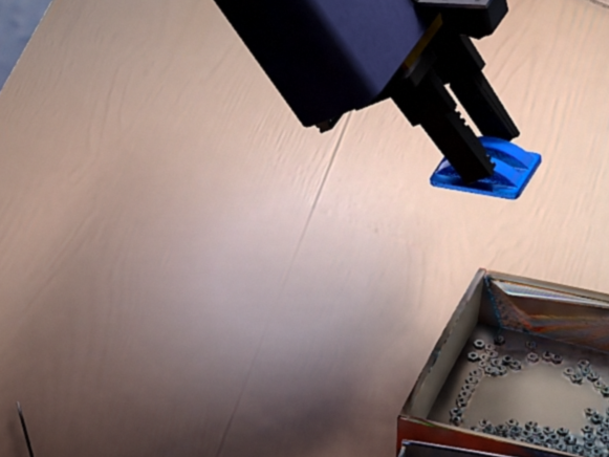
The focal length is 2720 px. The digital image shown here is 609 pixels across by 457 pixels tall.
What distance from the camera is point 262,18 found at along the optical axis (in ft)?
3.88

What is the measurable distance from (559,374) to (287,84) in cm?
22.8

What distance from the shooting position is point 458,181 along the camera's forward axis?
1.27m

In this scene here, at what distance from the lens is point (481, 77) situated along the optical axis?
127.1cm

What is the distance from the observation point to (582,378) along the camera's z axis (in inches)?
52.03

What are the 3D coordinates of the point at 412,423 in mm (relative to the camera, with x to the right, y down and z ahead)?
(50, 90, 1256)

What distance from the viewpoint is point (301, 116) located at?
3.960 ft

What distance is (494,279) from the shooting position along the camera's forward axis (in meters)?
1.33

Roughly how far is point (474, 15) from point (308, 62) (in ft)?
0.27

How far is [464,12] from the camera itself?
47.86 inches

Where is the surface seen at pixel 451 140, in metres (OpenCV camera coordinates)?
(0.068, -0.040, 1.252)

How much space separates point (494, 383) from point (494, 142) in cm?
12.4

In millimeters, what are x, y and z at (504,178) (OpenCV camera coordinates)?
(93, -23, 1262)

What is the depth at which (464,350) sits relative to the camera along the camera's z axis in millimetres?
1340

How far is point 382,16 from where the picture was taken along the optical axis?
120.3 cm
